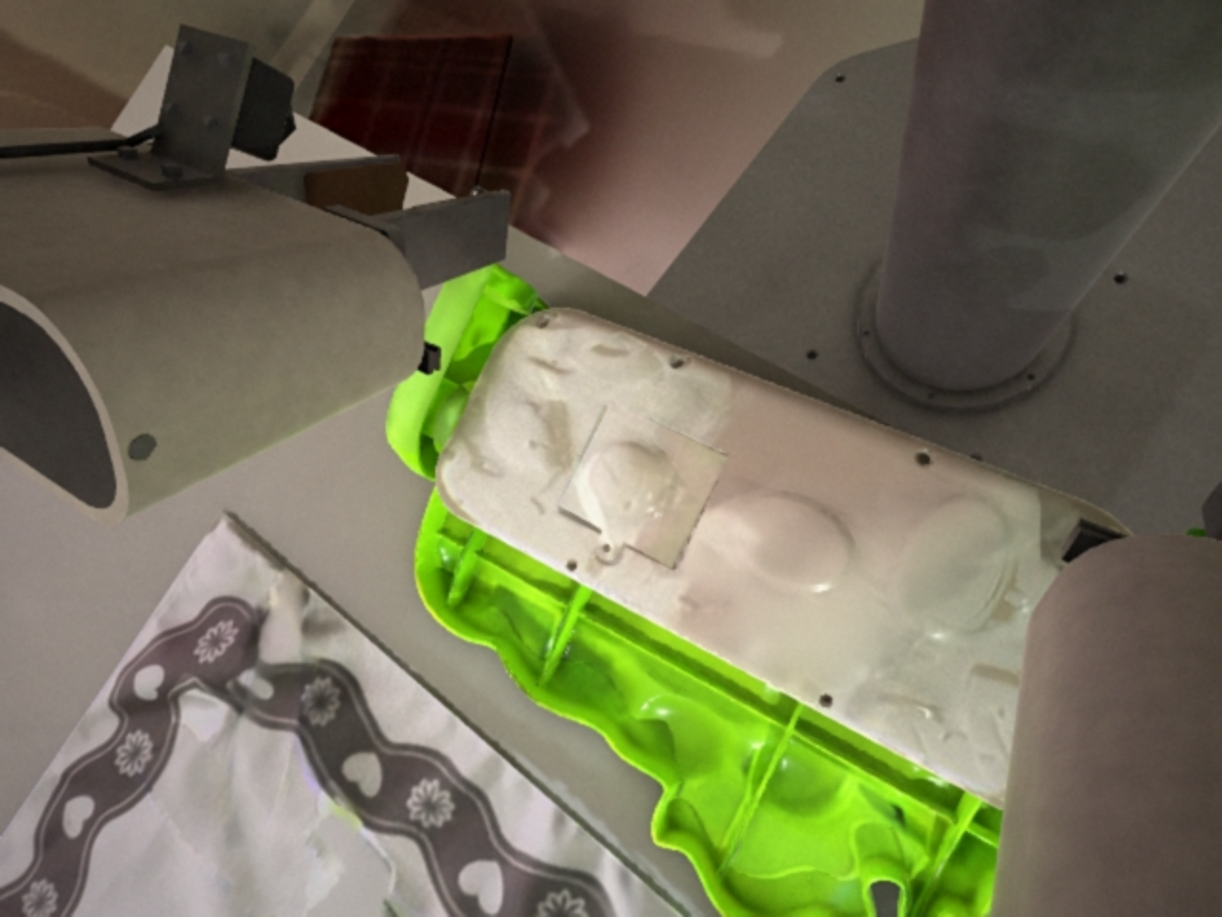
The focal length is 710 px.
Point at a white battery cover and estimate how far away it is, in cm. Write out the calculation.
Pixel: (642, 503)
Endpoints: (604, 559), (670, 428)
Apparent size = sqrt((670 - 604)^2 + (559 - 428)^2) = 147 px
Real size: about 5.9 cm
Distance = focal length * real size / apparent size = 710 * 5.9 / 147 = 28.5 cm
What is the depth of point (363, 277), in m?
0.171
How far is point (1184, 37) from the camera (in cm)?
26.7
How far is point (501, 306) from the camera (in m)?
0.362
